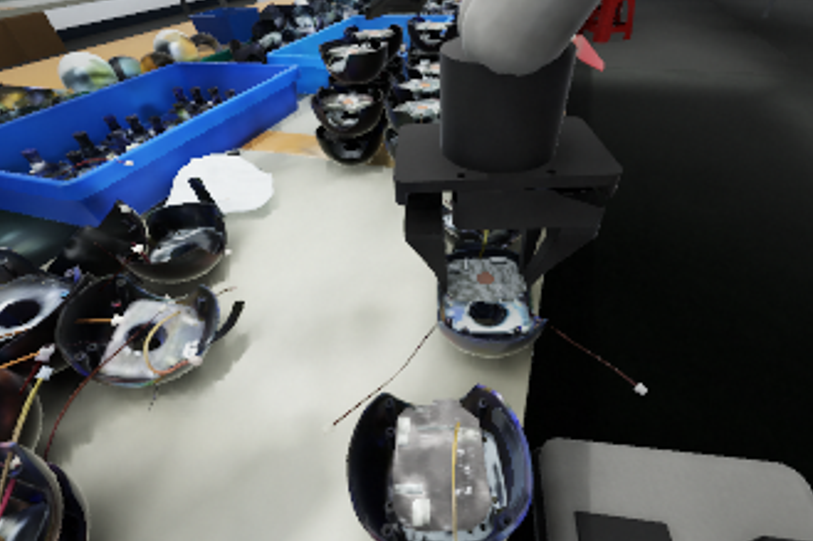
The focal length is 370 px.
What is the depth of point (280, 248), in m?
0.362
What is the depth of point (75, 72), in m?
0.719
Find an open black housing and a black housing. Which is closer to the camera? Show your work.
Open black housing: pixel (196, 230), depth ≈ 35.6 cm
Black housing: pixel (186, 329), depth ≈ 27.2 cm
Comparison: 27.2 < 35.6
Closer: black housing
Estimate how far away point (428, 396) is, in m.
0.242
